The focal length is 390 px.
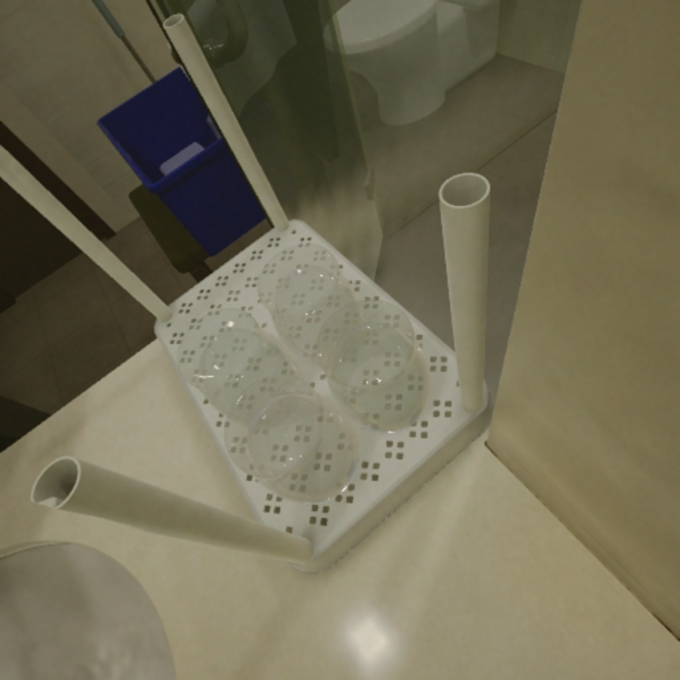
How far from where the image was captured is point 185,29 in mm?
260

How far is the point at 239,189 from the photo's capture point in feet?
3.06

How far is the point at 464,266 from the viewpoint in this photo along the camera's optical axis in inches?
5.61

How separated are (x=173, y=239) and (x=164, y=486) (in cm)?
88.5

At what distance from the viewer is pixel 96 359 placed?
155.2 centimetres

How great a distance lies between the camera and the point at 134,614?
0.41m

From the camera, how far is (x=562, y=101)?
8.0cm

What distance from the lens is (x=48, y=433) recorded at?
1.385ft

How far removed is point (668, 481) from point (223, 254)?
1691 millimetres

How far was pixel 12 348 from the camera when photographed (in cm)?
171.5

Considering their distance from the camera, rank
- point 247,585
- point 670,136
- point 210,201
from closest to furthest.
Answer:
point 670,136
point 247,585
point 210,201

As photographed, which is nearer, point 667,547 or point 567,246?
point 567,246

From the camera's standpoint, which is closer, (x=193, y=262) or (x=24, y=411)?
(x=24, y=411)

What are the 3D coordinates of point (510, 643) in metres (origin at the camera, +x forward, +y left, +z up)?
(0.245, -0.106, -0.188)

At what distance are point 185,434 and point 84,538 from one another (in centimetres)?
12.1

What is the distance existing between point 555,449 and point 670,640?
147 mm

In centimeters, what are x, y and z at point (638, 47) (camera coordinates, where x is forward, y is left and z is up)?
(6.4, -4.8, 4.7)
